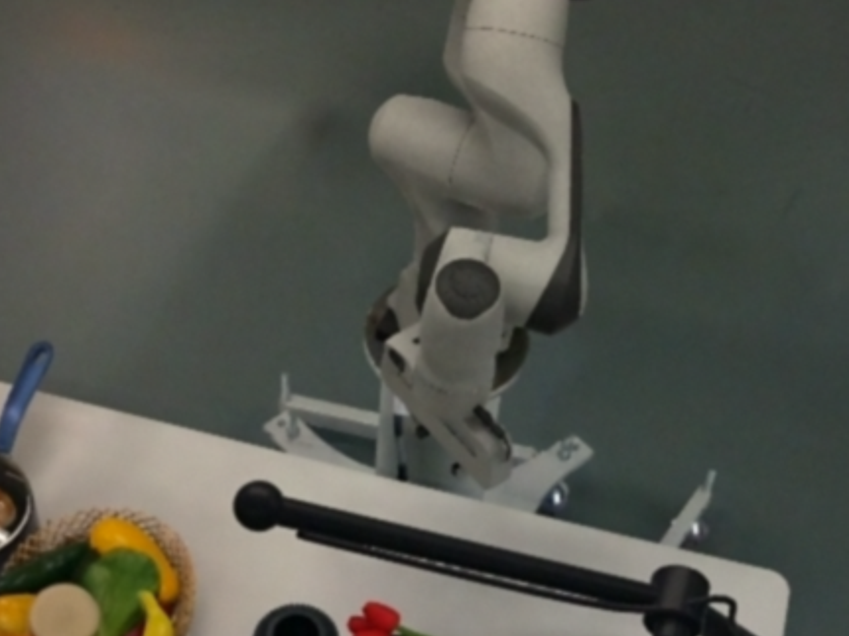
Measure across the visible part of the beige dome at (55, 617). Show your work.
Physical size ≈ 7.9 cm
Edge pixels: (30, 617), (100, 617)
Size in pixels = 100 - 30 = 70 px
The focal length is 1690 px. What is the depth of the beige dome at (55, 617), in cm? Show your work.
Depth = focal length * physical size / size in pixels = 1690 * 7.9 / 70 = 190.7 cm
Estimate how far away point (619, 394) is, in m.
3.379
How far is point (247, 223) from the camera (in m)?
3.516
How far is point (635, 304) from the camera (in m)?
3.528
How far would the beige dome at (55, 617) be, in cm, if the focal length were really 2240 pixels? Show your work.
Depth = focal length * physical size / size in pixels = 2240 * 7.9 / 70 = 252.8 cm
